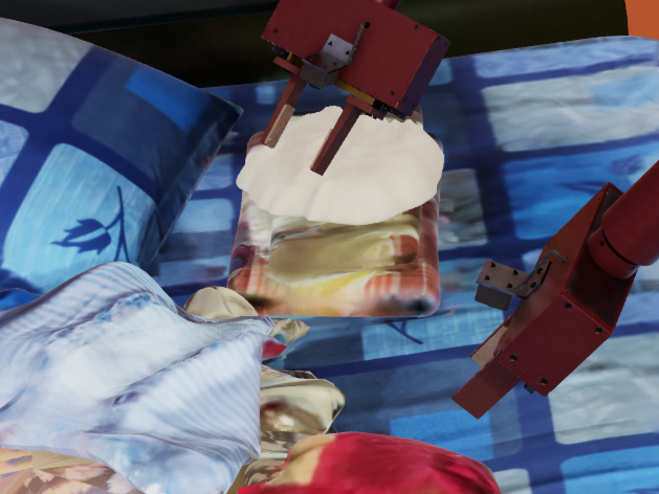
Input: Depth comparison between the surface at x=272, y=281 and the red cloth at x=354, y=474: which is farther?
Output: The surface at x=272, y=281.
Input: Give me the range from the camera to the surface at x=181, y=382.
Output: Approximately 8 feet.
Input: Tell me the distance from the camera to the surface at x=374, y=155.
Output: Approximately 10 feet.
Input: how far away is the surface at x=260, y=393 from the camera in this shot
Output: Approximately 9 feet.
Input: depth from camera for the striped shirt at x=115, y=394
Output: Approximately 8 feet.
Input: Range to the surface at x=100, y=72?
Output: Approximately 11 feet.
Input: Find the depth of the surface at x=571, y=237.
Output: Approximately 7 feet.
